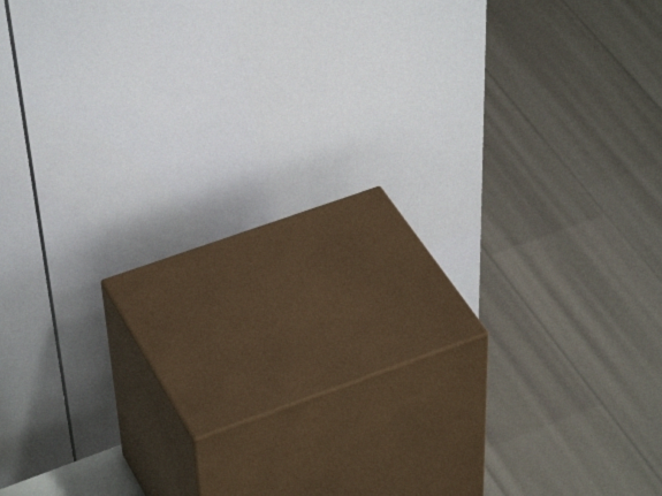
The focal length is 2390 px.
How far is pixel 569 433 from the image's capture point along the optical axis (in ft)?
10.299

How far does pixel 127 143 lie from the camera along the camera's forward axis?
78.80 inches

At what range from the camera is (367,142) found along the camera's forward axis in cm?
212.8

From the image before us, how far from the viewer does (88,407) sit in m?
2.187

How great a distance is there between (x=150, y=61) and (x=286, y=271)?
206 millimetres

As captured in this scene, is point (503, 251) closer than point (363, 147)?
No

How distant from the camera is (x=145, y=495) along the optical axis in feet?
6.865

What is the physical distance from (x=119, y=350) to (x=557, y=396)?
1285 millimetres

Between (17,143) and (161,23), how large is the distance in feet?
0.503

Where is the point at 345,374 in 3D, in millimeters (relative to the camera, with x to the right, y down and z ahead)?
(12, 101, 1897)

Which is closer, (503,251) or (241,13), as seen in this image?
(241,13)

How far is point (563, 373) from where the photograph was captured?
10.554 feet

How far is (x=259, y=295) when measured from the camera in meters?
1.964

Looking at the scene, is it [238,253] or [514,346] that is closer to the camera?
[238,253]

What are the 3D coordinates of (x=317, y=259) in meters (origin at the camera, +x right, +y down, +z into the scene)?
(-0.012, 0.010, 1.993)

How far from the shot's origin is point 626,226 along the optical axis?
3422mm

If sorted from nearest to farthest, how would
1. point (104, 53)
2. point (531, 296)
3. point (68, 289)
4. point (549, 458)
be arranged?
point (104, 53)
point (68, 289)
point (549, 458)
point (531, 296)

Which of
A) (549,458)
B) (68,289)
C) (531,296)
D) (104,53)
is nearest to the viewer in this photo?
(104,53)

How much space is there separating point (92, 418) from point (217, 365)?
325mm

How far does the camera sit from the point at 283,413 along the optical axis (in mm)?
1877

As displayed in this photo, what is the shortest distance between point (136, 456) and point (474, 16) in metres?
0.484

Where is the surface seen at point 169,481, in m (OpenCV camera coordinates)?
(-0.134, 0.194, 1.980)

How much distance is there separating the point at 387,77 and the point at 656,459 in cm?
116.1
